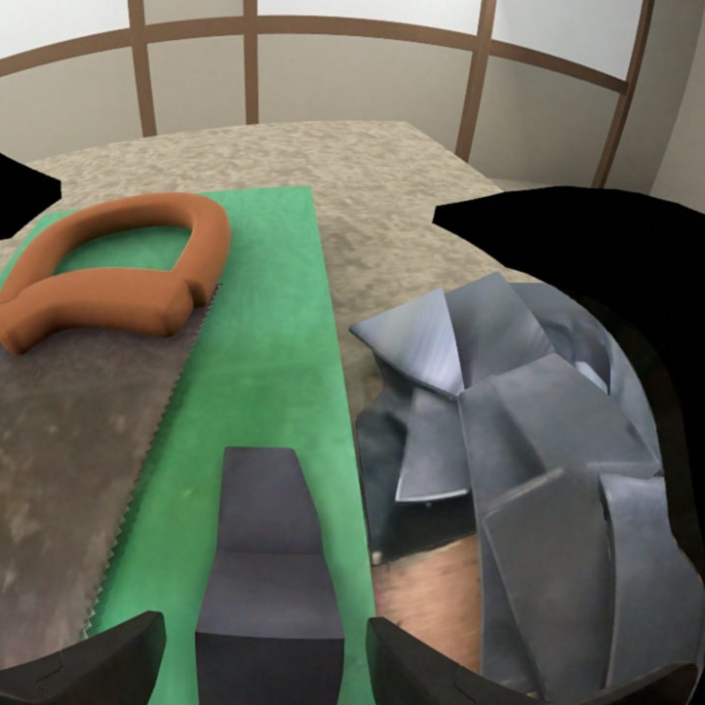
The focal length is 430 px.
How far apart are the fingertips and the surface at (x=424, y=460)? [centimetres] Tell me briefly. Around 10.5 cm to the surface at (x=424, y=460).
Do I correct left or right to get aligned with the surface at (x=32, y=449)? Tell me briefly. Left.
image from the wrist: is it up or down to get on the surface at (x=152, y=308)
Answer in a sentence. Nudge it up.
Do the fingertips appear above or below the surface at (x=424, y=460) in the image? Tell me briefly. In the image, the fingertips are below the surface at (x=424, y=460).
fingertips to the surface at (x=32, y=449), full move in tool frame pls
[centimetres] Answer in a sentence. It's 10.5 cm to the left, 3.5 cm up and 6.4 cm forward.
